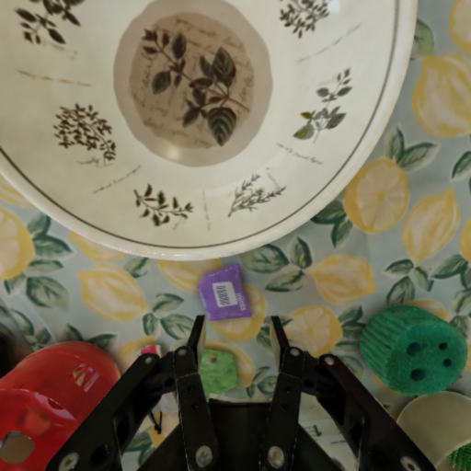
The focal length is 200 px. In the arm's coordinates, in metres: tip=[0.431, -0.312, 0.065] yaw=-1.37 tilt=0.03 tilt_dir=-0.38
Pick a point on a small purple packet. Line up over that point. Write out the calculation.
Small purple packet: pixel (224, 290)
Going straight down, the gripper lands at: (235, 289)
Offset right in the picture ~ -0.013 m
Offset up in the picture ~ 0.000 m
Picture right, in the arm's axes = (cos(yaw), sin(yaw)) = (cos(-1.37), sin(-1.37)) = (0.199, -0.980)
Picture up, in the arm's axes = (-sin(yaw), cos(yaw)) = (0.980, 0.199)
Move = offset right * picture right + offset up * picture up = -0.013 * (0.199, -0.980) + 0.000 * (0.980, 0.199) = (-0.003, 0.013) m
Target = tip + move = (0.431, -0.312) + (-0.003, 0.013) = (0.428, -0.299) m
Distance to move = sqrt((-0.003)**2 + 0.013**2) = 0.013 m
Lined up before the move (within 0.02 m)? 0.013 < 0.02, so yes
